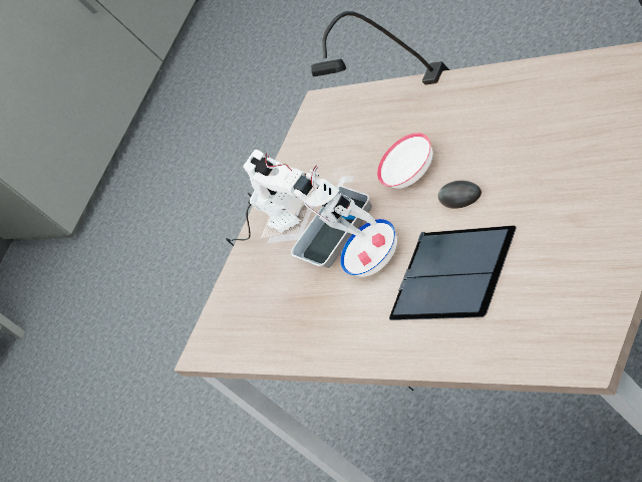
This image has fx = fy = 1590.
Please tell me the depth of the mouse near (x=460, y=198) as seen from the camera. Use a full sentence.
Relative to the camera, the mouse near (x=460, y=198) sits at a depth of 3.27 metres.
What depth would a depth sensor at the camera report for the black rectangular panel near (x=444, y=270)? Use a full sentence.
The camera is separated from the black rectangular panel near (x=444, y=270) by 3.20 metres.
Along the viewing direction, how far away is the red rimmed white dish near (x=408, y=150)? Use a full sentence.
The z-distance from the camera to the red rimmed white dish near (x=408, y=150) is 3.51 metres.
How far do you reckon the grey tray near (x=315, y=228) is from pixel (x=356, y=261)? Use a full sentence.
From the grey tray near (x=315, y=228) to pixel (x=356, y=261) it is 0.20 metres.
